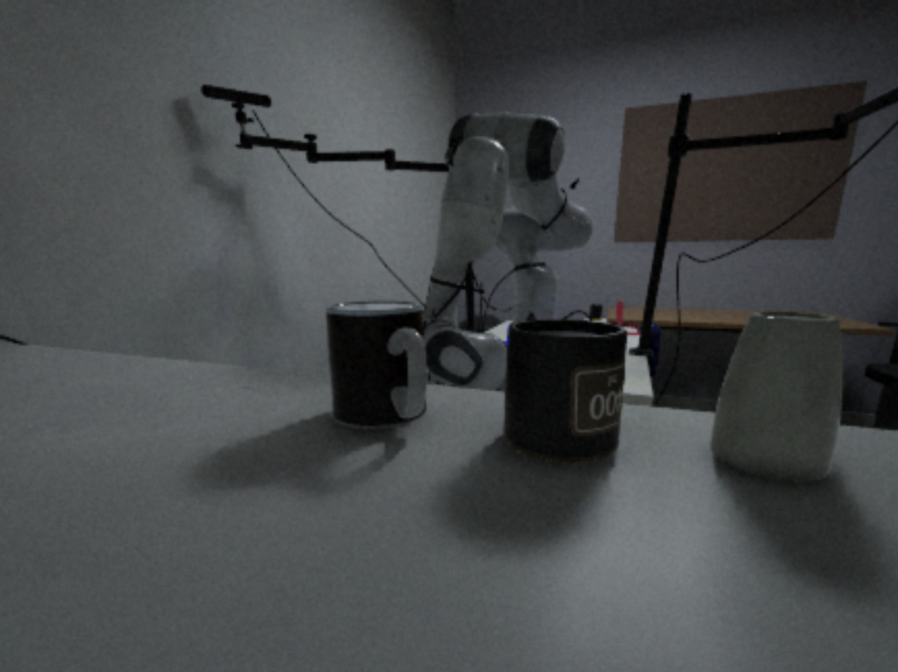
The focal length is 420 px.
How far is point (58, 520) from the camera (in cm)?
23.7
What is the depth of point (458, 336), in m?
0.753
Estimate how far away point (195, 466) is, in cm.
29.8
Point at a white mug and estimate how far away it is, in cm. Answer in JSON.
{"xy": [799, 354], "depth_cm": 26.0}
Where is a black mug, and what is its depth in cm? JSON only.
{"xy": [541, 375], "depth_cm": 29.0}
